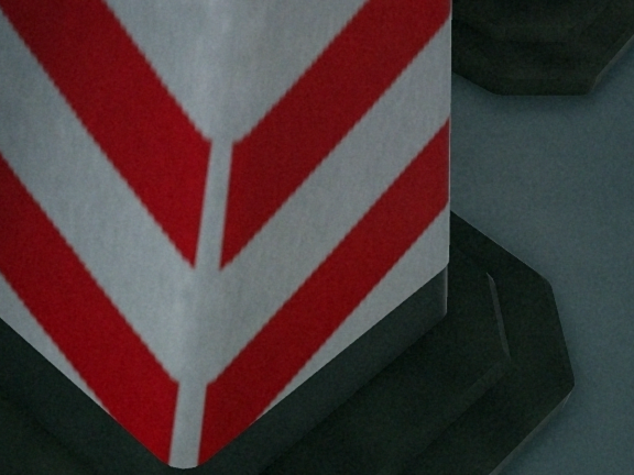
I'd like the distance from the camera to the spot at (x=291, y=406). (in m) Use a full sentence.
The camera is separated from the spot at (x=291, y=406) by 0.718 m.

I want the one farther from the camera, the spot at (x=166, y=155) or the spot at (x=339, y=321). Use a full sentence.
Between the spot at (x=166, y=155) and the spot at (x=339, y=321), the object deeper in the scene is the spot at (x=339, y=321).

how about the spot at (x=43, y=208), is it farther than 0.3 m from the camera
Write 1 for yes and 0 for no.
1

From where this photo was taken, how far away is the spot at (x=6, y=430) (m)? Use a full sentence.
The spot at (x=6, y=430) has a depth from the camera of 0.719 m.

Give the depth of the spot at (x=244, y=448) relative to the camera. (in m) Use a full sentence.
The camera sees the spot at (x=244, y=448) at a depth of 0.698 m.

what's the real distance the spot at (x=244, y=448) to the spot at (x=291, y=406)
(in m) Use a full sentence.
As the crow flies, the spot at (x=244, y=448) to the spot at (x=291, y=406) is 0.037 m.

